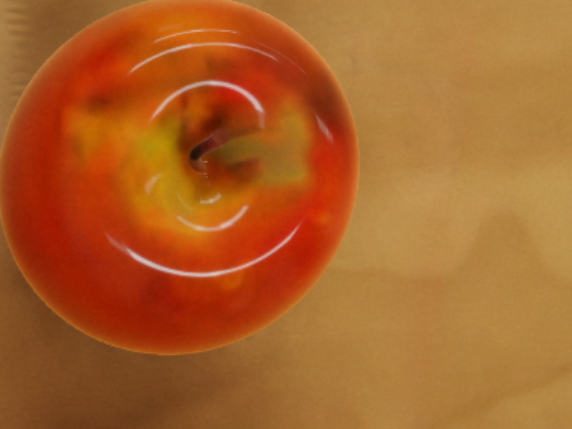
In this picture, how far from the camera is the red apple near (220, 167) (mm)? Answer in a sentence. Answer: The depth is 235 mm.
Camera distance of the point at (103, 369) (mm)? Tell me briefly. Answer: Roughly 294 mm from the viewpoint.
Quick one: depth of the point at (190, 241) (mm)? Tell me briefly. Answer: 225 mm or so.
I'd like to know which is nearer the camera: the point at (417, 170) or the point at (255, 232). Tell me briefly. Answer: Looks like the point at (255, 232).
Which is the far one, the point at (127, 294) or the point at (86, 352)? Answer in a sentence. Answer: The point at (86, 352) is further.
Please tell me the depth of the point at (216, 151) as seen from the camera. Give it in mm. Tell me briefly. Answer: About 234 mm.
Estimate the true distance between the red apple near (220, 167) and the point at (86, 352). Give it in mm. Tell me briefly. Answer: Straight line: 82 mm.
